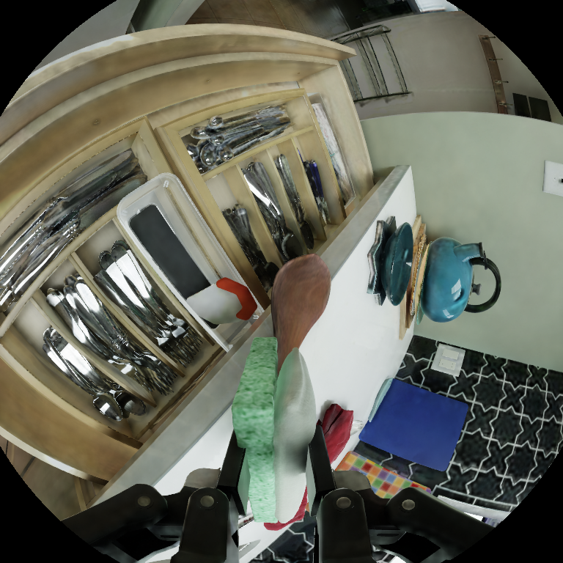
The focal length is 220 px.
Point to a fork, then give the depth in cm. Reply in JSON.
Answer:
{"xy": [178, 332], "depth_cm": 28.4}

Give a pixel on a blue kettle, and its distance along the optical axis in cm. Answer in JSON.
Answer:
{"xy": [451, 267], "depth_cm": 37.1}

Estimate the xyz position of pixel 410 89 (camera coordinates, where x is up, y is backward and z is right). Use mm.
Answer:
(1316, -957, 883)

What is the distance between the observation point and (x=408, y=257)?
1.131ft

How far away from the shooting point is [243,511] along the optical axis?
0.048 m

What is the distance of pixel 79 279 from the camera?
0.596 feet

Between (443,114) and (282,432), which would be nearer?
(282,432)

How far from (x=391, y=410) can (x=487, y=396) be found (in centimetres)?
37.0

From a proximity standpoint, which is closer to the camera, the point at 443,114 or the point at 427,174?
the point at 443,114

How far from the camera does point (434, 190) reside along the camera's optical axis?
0.410 m

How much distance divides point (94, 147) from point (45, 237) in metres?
0.109

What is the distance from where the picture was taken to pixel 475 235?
15.70 inches

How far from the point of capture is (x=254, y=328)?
0.826 ft

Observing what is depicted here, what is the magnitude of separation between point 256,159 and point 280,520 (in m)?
0.427

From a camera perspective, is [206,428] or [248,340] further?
[248,340]

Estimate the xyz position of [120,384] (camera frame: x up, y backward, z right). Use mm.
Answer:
(-132, -215, -207)

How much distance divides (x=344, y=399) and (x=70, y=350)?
407mm

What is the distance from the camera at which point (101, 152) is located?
14.8cm

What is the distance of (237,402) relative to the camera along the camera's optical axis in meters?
0.067

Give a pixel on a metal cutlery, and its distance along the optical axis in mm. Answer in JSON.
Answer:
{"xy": [243, 233], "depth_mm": 333}
